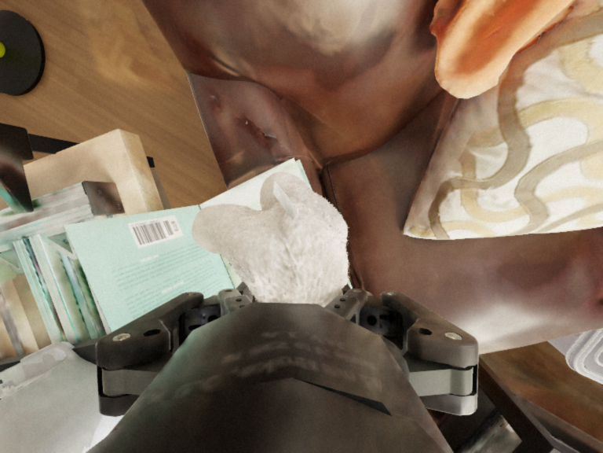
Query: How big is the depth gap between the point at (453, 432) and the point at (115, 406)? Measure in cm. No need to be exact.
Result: 78
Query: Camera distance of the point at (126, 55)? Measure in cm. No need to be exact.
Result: 103
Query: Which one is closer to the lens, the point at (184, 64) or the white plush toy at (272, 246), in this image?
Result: white plush toy at (272, 246)
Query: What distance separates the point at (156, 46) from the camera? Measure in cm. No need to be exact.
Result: 101
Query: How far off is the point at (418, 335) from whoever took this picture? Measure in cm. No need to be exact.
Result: 9
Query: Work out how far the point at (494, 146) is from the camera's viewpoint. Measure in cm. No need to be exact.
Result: 31
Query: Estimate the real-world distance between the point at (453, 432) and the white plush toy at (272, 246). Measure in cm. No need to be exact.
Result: 115
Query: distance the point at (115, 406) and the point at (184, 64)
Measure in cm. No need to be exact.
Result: 39
